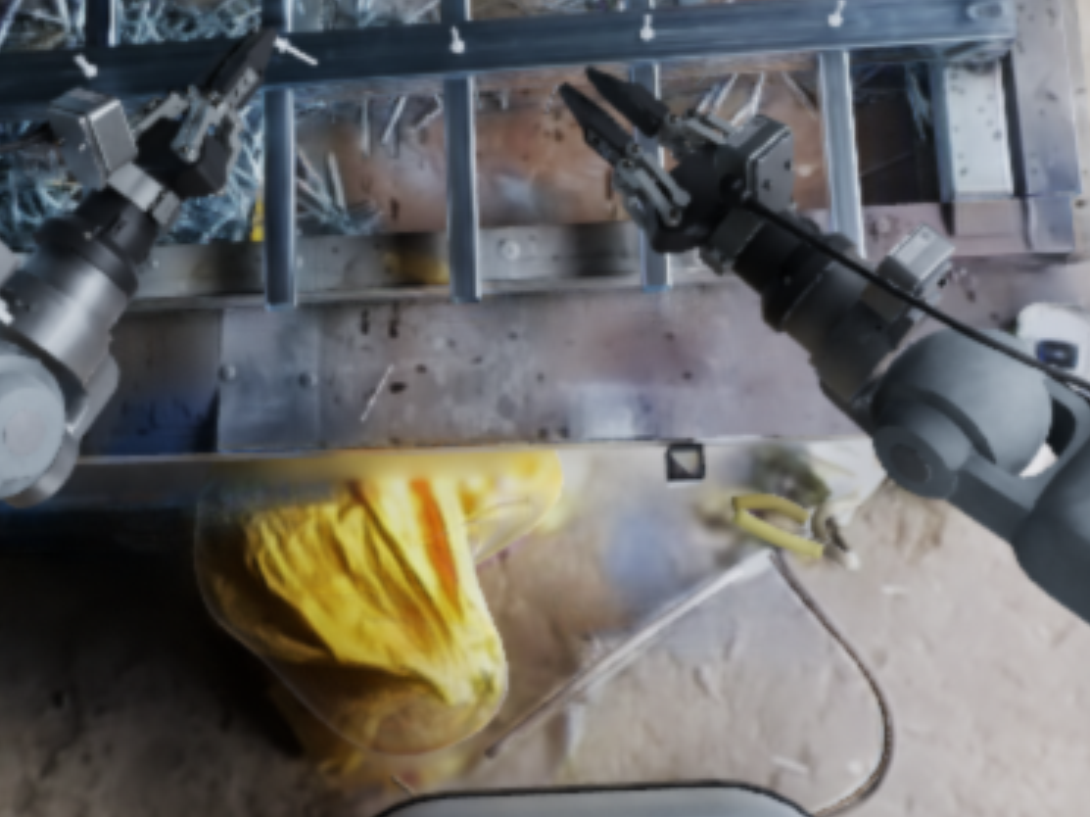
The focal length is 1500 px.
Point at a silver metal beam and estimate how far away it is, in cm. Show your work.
Location: (962, 89)
Endpoints: (934, 133), (1007, 126)
Apparent span = √((1007 - 934)² + (133 - 126)²) = 73 px
Physical span ≈ 4.9 cm
Distance = focal length · physical span / apparent span = 1500 · 4.9 / 73 = 100.7 cm
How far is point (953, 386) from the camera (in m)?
0.816
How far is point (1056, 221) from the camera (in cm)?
101.9
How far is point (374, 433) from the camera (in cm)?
106.9
